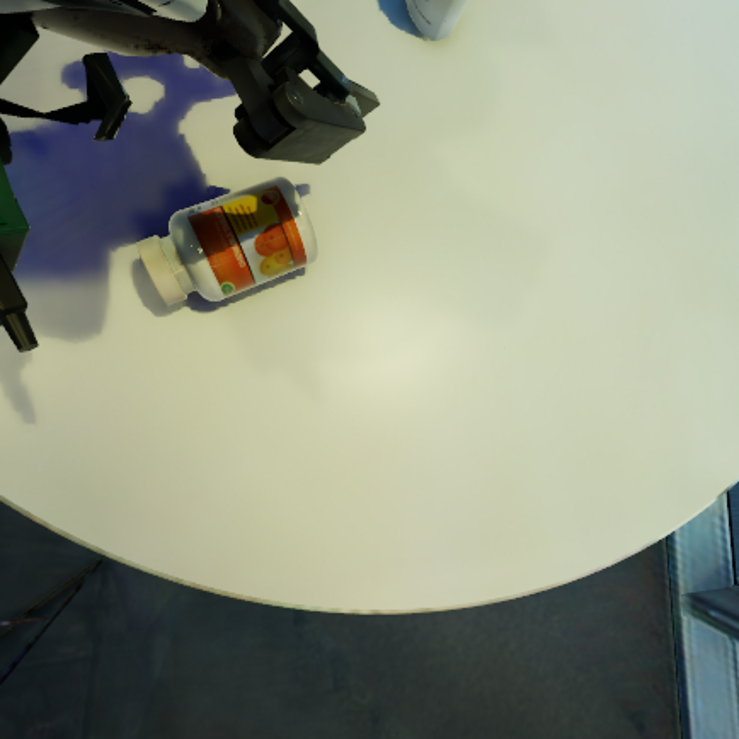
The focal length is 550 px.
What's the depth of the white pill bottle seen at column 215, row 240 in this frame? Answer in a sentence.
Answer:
The white pill bottle seen at column 215, row 240 has a depth from the camera of 31.3 centimetres.
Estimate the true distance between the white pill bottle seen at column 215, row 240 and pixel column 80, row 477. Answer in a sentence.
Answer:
The real-world distance between the white pill bottle seen at column 215, row 240 and pixel column 80, row 477 is approximately 16.5 centimetres.
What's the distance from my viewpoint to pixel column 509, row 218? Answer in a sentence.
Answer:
In camera coordinates, pixel column 509, row 218 has a depth of 40.5 centimetres.
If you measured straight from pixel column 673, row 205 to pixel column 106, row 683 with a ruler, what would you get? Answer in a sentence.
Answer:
The segment joining pixel column 673, row 205 and pixel column 106, row 683 has a length of 148.5 centimetres.
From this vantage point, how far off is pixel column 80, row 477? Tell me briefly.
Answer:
The scene depth at pixel column 80, row 477 is 34.6 centimetres.
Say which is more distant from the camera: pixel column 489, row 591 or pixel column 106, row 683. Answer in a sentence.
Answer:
Of pixel column 489, row 591 and pixel column 106, row 683, the more remote from the camera is pixel column 106, row 683.
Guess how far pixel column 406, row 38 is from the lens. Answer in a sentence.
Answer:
Seen from the camera, pixel column 406, row 38 lies at a depth of 40.1 centimetres.
